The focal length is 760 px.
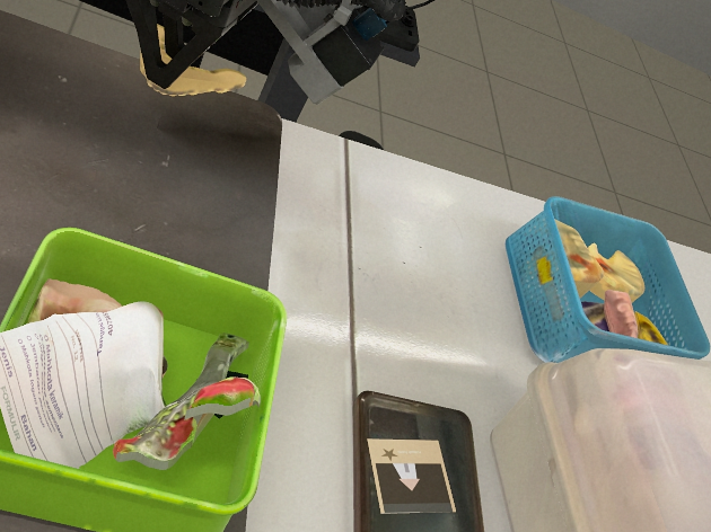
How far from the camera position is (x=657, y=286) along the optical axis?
26.35 inches

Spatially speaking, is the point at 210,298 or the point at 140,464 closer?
the point at 140,464

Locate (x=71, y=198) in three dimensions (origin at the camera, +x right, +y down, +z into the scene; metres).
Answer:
(-0.190, -0.045, 0.505)

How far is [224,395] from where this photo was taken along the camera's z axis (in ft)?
1.16

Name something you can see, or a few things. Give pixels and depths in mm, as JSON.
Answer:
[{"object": "yellow denture arch", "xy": [218, 83], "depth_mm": 501}, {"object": "grey forked model", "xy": [191, 410], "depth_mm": 347}]

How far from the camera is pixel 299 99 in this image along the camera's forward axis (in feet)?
2.77

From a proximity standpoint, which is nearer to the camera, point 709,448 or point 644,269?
point 709,448

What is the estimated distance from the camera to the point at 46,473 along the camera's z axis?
13.41 inches

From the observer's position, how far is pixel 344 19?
1.335 ft

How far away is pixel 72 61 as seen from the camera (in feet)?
1.92

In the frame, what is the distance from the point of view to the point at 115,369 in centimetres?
40.4

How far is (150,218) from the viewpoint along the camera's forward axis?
523 millimetres

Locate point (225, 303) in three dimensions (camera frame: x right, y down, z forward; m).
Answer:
(-0.077, 0.022, 0.445)

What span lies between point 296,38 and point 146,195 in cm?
17.5

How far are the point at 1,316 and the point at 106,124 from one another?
0.18m

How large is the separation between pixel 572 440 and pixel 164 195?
321mm

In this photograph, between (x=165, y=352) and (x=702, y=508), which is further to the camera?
(x=165, y=352)
